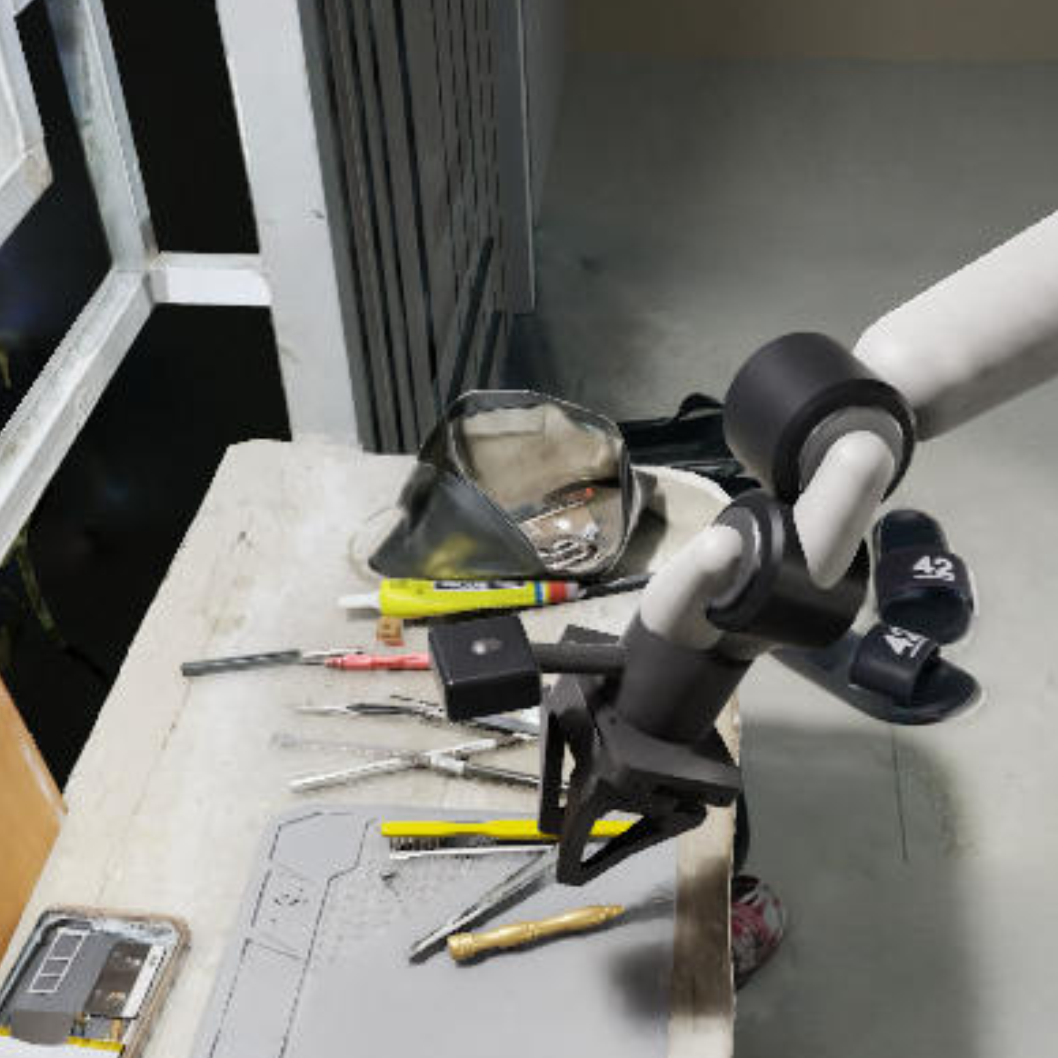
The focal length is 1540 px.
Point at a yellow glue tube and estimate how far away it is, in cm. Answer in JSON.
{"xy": [454, 598], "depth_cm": 98.1}
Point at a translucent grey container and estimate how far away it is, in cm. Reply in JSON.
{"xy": [451, 530], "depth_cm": 99.9}
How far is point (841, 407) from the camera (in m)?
0.597
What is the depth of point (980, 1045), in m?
1.438
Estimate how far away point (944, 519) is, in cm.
204.7
